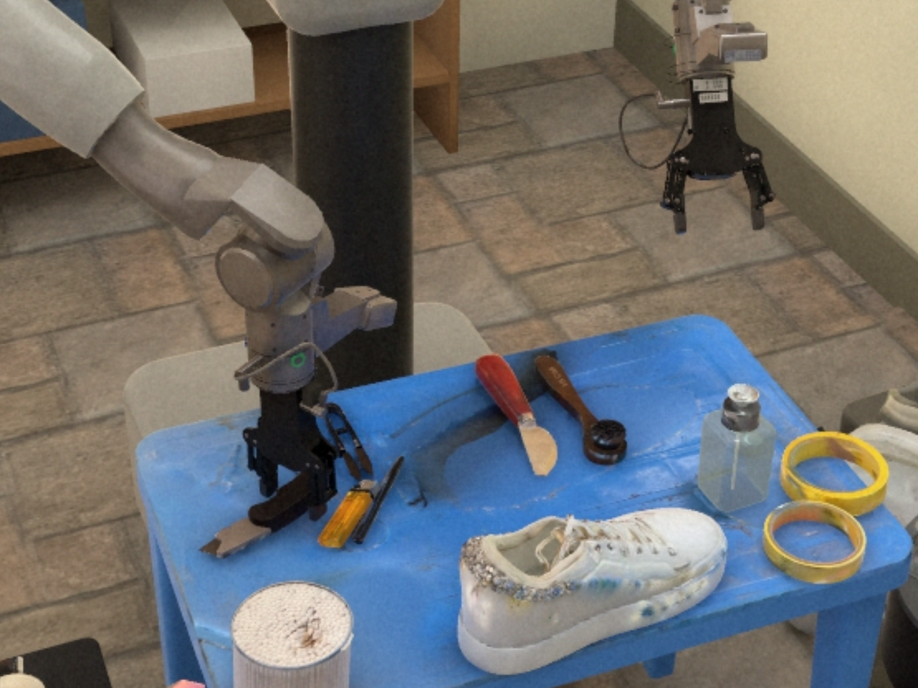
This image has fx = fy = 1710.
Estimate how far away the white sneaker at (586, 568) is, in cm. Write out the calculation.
Physical size ≈ 11.6 cm
Edge pixels: (571, 514), (605, 638)
Size in pixels = √((605 - 571)² + (638 - 514)²) = 129 px
Depth = focal length × physical size / size in pixels = 1710 × 11.6 / 129 = 153.8 cm
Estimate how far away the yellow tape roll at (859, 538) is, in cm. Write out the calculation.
Physical size ≈ 9.1 cm
Edge pixels: (764, 533), (864, 550)
Size in pixels = √((864 - 764)² + (550 - 533)²) = 101 px
Depth = focal length × physical size / size in pixels = 1710 × 9.1 / 101 = 154.1 cm
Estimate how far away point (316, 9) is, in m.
1.654
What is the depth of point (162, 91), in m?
2.977
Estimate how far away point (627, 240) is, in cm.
304.0
